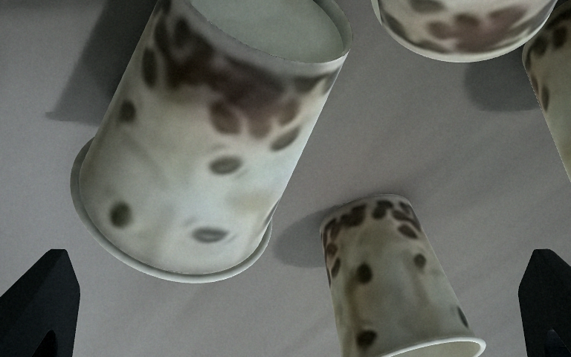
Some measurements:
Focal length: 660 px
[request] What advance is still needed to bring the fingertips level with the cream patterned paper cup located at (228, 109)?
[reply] 0.064 metres
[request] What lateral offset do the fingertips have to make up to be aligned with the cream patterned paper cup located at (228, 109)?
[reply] 0.019 metres left
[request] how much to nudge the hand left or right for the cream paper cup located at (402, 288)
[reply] 0.056 metres right
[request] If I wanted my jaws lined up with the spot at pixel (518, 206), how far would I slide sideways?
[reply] 0.148 metres right
